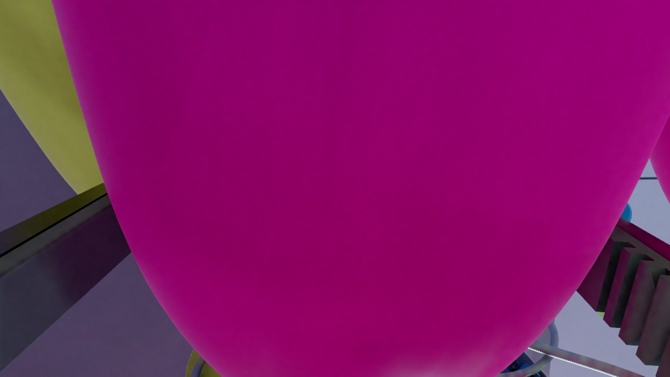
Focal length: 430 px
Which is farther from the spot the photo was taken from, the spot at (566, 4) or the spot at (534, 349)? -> spot at (534, 349)
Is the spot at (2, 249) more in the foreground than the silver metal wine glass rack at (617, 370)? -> Yes
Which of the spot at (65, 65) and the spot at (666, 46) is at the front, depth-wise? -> spot at (666, 46)
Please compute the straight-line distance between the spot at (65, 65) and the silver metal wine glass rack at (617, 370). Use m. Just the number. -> 0.188
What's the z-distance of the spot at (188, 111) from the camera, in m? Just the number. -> 0.034
